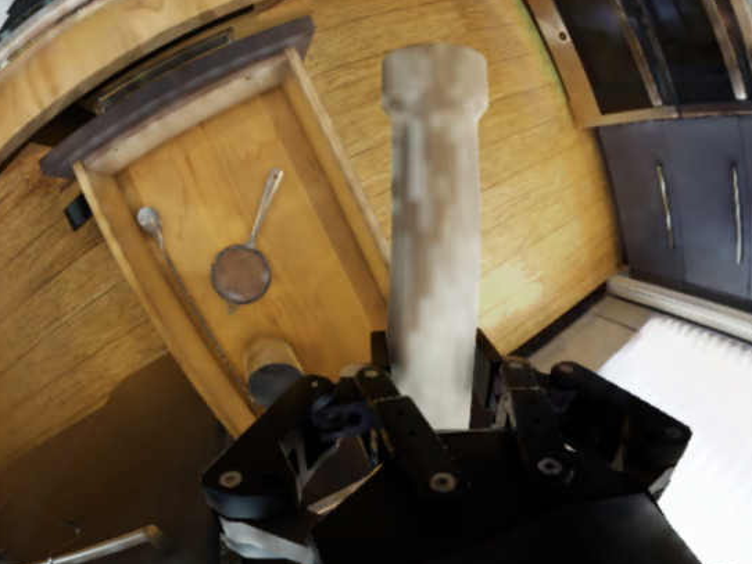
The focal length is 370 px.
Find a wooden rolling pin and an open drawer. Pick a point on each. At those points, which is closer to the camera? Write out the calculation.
Wooden rolling pin: at (441, 107), depth ≈ 11.2 cm
Open drawer: at (219, 138), depth ≈ 40.2 cm
Depths: 11.2 < 40.2
Answer: wooden rolling pin
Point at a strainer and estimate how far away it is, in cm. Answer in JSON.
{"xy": [250, 274], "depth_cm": 43.6}
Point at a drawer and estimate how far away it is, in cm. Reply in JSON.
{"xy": [650, 178], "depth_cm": 104.1}
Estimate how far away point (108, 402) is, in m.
0.757
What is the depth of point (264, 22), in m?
0.869
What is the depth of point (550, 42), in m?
1.031
